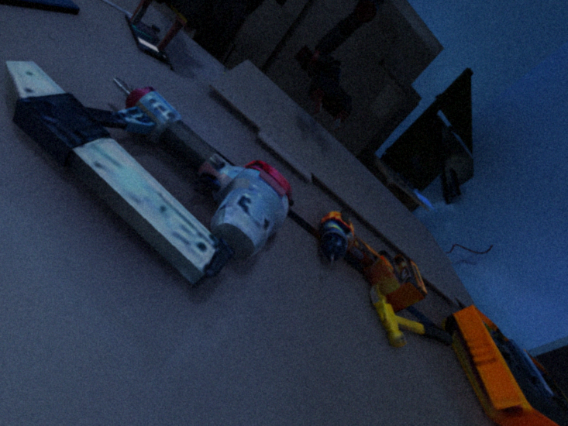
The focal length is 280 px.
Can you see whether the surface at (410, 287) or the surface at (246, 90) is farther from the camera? I think the surface at (246, 90).
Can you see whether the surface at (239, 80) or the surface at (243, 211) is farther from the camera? I think the surface at (239, 80).
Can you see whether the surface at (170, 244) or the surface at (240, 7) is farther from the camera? I think the surface at (240, 7).
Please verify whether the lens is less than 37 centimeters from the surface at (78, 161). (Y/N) Y
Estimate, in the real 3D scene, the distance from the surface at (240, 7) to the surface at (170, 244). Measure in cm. Approximately 116.3 centimeters.
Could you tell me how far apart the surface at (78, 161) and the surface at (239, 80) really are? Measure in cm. My estimate is 66.9 centimeters.
